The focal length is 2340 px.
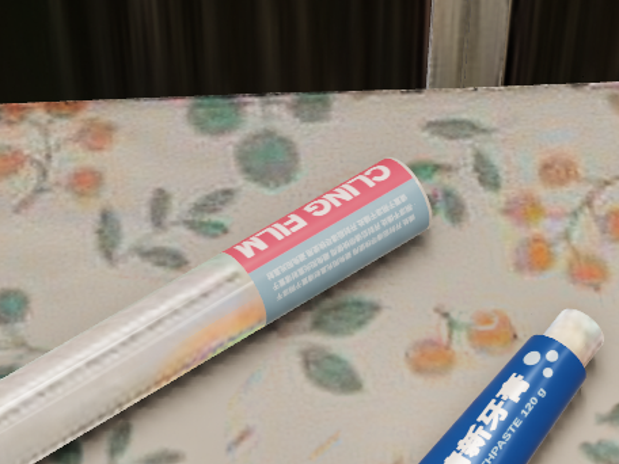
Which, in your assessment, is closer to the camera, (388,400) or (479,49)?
(388,400)

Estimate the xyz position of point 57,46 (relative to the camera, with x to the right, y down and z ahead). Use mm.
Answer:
(-187, -138, 1755)

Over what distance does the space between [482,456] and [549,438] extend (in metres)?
0.05

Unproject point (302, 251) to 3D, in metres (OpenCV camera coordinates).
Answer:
(-0.003, 0.009, 1.070)

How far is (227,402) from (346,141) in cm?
16.6

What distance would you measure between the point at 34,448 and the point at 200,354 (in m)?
0.09

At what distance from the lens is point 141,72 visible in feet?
5.85

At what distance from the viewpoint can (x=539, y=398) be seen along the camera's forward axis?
102.9cm

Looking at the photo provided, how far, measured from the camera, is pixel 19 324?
1.09 m

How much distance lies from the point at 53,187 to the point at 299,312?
141mm

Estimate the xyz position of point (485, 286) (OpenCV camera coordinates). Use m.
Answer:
(0.083, 0.026, 1.104)

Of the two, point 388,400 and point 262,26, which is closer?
point 388,400

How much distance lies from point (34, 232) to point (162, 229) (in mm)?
61

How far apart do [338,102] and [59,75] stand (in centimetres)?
63.9

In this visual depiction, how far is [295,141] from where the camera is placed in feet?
3.81

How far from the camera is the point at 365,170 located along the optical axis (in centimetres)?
110.5

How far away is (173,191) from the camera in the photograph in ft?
3.74

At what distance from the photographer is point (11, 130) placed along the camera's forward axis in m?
1.17

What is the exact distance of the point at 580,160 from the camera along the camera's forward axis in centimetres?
115.3

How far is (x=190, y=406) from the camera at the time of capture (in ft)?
3.49
